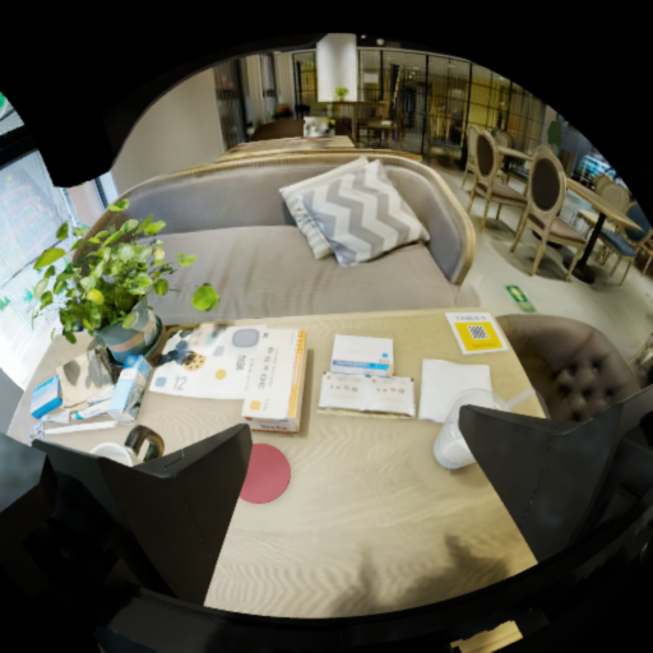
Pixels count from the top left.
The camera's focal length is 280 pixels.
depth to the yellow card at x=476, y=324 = 526 mm.
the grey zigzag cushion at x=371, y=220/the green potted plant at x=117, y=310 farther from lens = The grey zigzag cushion.
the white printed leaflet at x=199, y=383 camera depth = 445 mm.
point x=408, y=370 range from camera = 459 mm.
